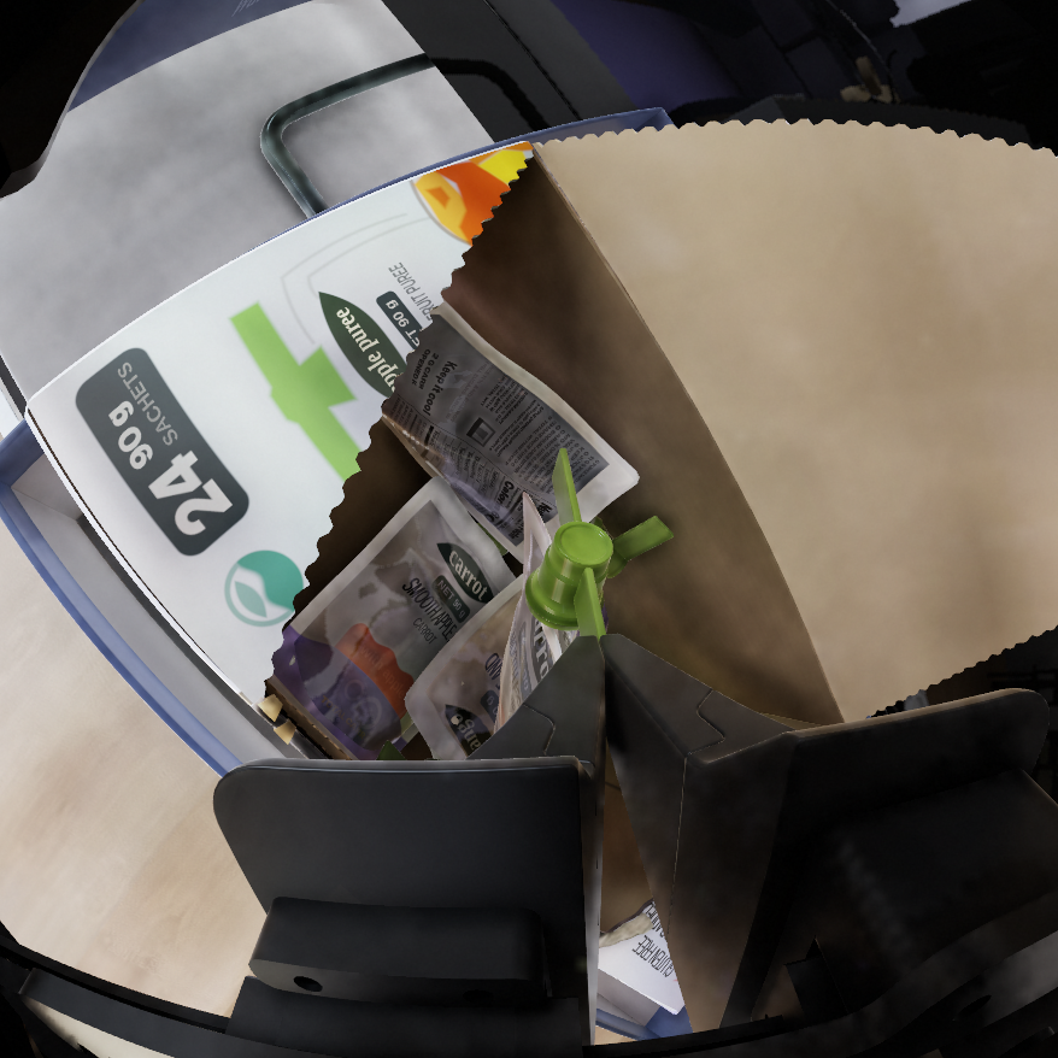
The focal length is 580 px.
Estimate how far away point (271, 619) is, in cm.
9.2
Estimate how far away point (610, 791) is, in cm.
27.2
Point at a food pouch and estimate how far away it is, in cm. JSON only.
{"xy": [562, 580], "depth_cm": 12.2}
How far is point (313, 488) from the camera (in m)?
0.094
